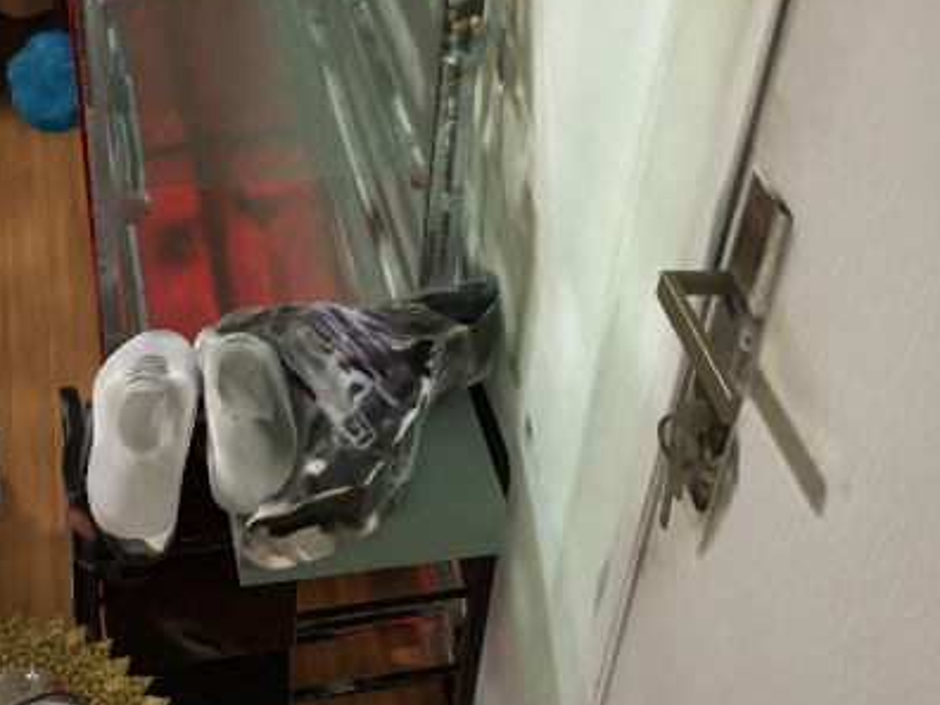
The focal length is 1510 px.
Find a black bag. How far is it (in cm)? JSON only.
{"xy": [380, 397], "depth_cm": 160.4}
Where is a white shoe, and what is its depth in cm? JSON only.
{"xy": [245, 471], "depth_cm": 153.5}
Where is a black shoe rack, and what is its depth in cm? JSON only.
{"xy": [464, 689], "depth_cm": 197.4}
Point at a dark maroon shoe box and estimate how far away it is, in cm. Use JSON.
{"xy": [191, 627], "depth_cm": 169.2}
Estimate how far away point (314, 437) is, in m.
1.601
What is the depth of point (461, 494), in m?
1.656
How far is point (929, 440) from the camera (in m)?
0.858
